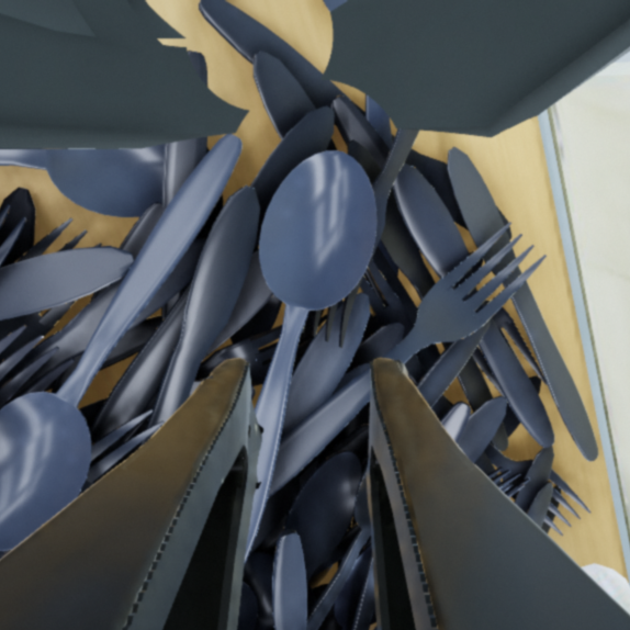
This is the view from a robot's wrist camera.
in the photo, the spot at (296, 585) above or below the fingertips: below
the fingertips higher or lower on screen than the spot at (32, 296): lower
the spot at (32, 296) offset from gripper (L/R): 89mm to the left
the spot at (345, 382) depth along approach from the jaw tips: 99mm
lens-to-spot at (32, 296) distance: 204mm
